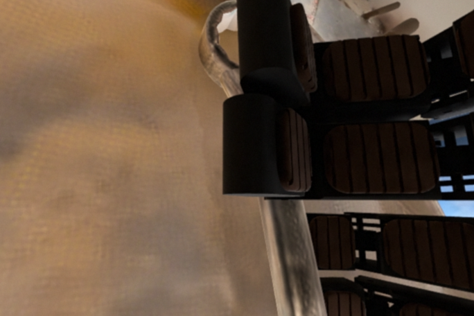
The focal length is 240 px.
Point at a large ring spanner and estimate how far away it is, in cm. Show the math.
Pixel: (289, 251)
Endpoints: (277, 312), (324, 304)
Span in pixels = √((324 - 277)² + (312 - 304)²) = 48 px
Physical span ≈ 1.5 cm
Distance from the camera = focal length · physical span / span in pixels = 240 · 1.5 / 48 = 7.5 cm
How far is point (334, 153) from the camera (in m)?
0.061
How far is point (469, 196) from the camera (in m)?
0.058
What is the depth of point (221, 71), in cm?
10.1
